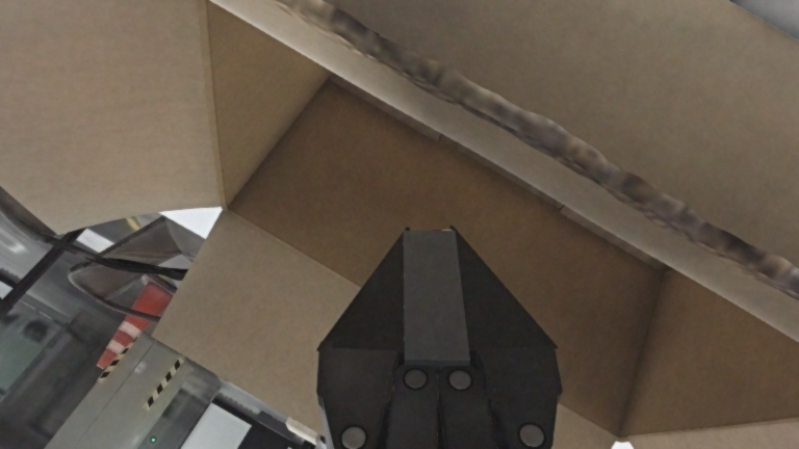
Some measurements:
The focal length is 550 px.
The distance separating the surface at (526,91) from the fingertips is 55 millimeters.
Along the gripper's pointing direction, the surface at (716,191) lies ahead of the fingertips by 22 millimeters.
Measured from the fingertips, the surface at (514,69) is 60 millimeters away.
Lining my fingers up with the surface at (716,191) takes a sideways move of 78 millimeters right.
